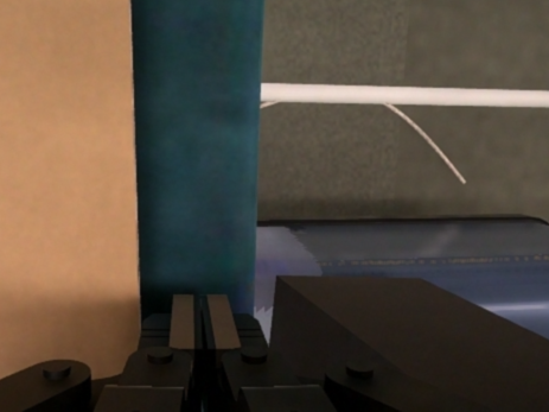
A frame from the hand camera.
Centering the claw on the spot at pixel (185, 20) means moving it 0.004m to the left and 0.078m up.
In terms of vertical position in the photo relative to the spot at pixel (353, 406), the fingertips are further up.
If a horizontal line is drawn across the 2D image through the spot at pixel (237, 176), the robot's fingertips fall below it.
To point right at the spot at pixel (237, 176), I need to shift 0.010m to the right and 0.039m up.
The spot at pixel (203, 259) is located 0.022m from the end effector's fingertips.
